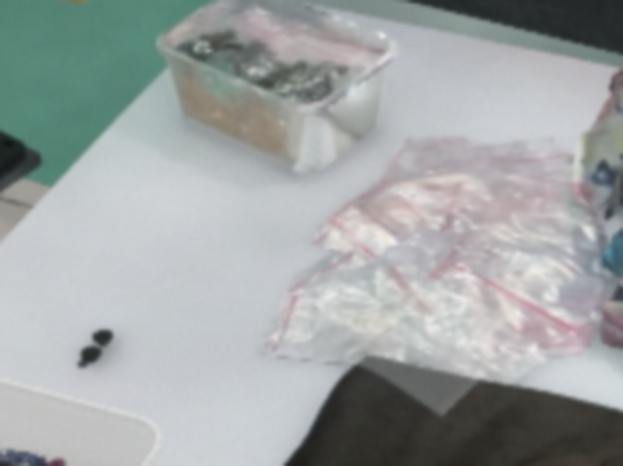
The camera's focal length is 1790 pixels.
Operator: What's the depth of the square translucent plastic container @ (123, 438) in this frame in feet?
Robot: 4.0 ft.
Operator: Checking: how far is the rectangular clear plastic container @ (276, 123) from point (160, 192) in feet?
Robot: 0.4 ft.
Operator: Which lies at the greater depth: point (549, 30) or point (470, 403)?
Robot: Point (549, 30).
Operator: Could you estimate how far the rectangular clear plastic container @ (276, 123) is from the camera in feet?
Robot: 4.9 ft.
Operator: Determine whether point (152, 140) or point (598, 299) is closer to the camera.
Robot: Point (598, 299).
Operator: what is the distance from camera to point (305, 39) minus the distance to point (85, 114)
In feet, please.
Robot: -2.0 ft.
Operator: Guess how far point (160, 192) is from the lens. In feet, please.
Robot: 5.0 ft.
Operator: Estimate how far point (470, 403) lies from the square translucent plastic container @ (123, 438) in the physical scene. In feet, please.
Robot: 0.8 ft.
